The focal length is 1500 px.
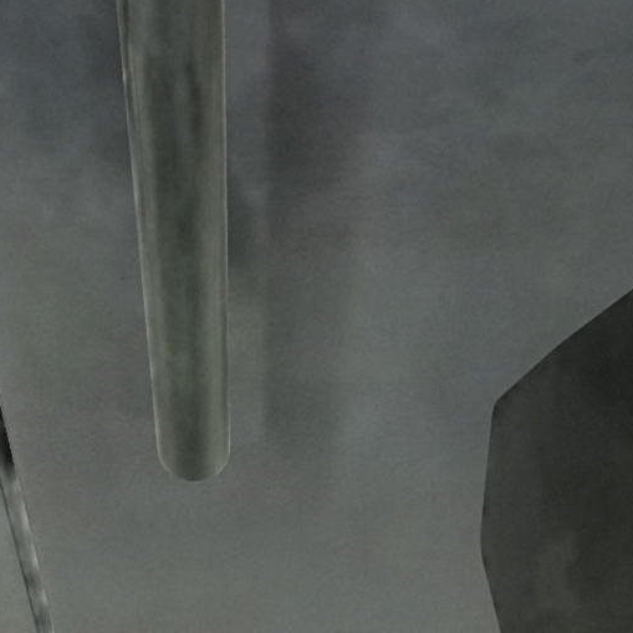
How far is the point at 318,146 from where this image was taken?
22.8cm

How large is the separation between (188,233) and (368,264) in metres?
0.071

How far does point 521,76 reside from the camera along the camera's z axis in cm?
21.7

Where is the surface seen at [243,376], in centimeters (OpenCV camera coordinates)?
(-1.4, 1.1, 28.1)

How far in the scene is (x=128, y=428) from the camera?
0.971ft

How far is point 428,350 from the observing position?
0.276 metres

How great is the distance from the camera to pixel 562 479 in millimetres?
78

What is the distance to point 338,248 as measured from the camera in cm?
24.9

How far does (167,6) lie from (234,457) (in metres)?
0.164

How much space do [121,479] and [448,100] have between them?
0.423 ft

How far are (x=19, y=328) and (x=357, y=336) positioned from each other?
6.1 cm

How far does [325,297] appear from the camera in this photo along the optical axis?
0.856ft

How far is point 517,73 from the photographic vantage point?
0.216 m

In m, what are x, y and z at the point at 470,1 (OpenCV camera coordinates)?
(0.021, -0.043, 0.204)

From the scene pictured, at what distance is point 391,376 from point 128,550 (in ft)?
0.299

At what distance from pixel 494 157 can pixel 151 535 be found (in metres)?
0.142

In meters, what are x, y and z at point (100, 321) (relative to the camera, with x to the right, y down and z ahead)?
(-0.038, 0.001, 0.265)

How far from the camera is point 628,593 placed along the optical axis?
69 millimetres
